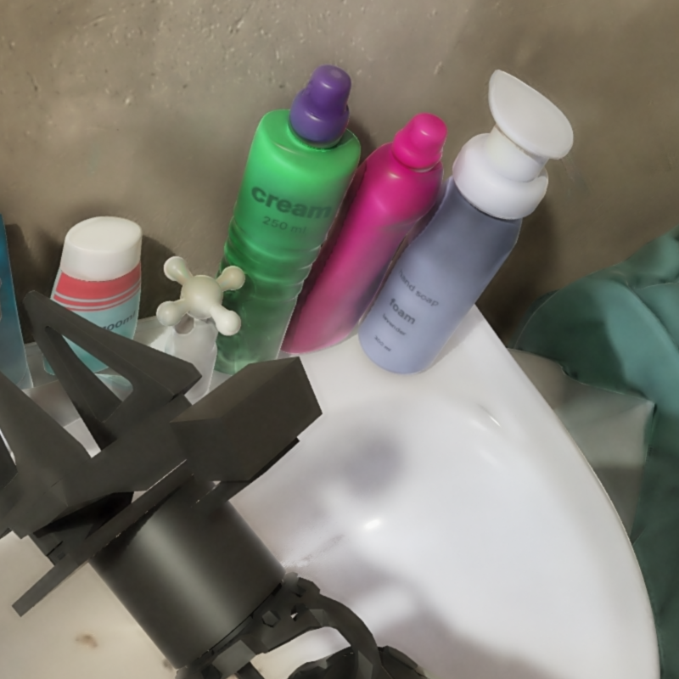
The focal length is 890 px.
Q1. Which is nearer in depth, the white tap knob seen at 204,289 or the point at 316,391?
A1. The white tap knob seen at 204,289

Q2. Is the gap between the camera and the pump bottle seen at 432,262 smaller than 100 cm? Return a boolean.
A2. True

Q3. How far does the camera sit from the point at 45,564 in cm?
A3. Approx. 50.9 cm

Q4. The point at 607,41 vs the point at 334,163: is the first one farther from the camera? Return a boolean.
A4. True

